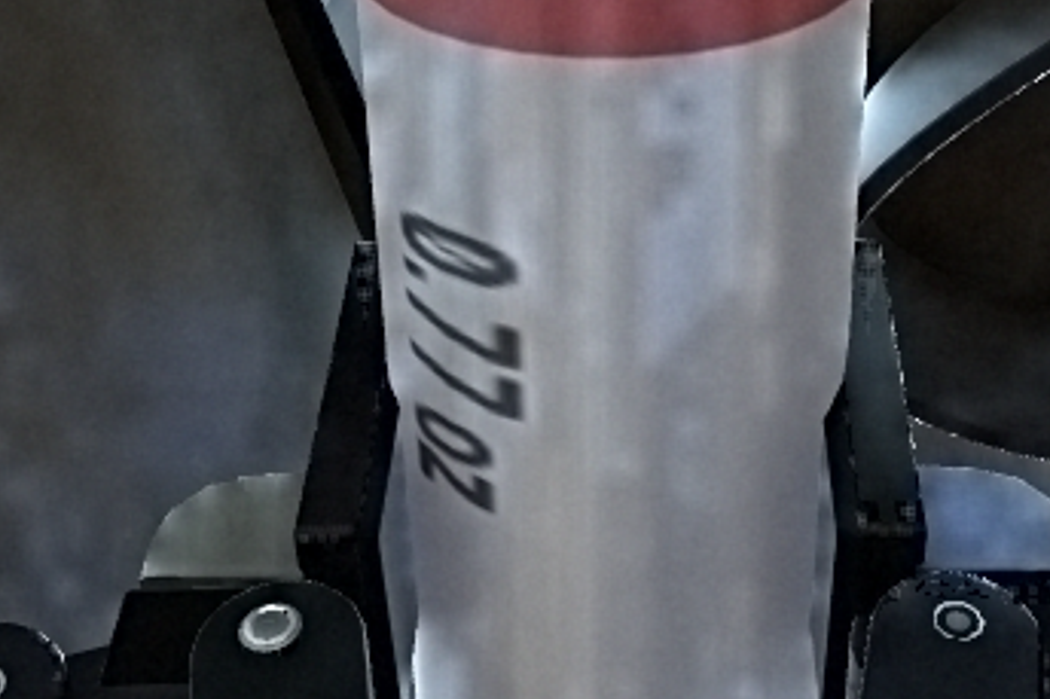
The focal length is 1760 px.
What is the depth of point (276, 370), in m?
0.25
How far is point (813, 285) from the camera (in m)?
0.13
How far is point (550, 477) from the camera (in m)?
0.13
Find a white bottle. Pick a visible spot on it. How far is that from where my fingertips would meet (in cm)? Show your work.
Where the fingertips would meet: pixel (622, 331), depth ≈ 16.8 cm
White bottle: pixel (578, 679), depth ≈ 14.2 cm
Forward = object depth - fingertip depth = 14.2 - 16.8 = -2.6 cm
Right of the fingertips ≈ -0.3 cm
Down from the fingertips ≈ 2.5 cm
Distance = sqrt(forward^2 + right^2 + down^2) = sqrt((-2.6)^2 + (-0.3)^2 + 2.5^2) = 3.6 cm
